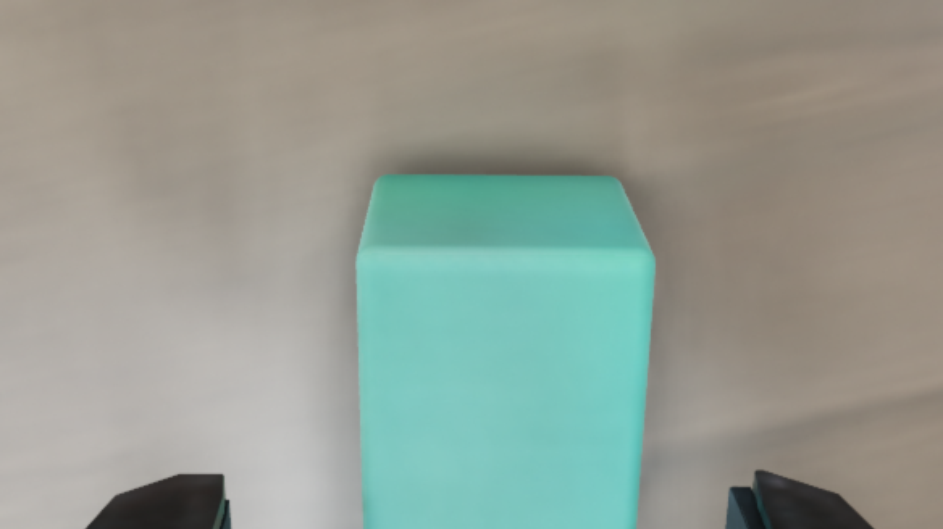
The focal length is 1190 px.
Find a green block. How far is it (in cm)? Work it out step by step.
Pixel: (477, 392)
Endpoints: (362, 455), (640, 455)
Apparent size = 640 - 362 = 278 px
Physical size ~ 2.9 cm
Distance = focal length * physical size / apparent size = 1190 * 2.9 / 278 = 12.4 cm
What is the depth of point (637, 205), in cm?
14.7
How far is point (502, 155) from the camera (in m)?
0.14
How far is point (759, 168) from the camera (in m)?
0.14
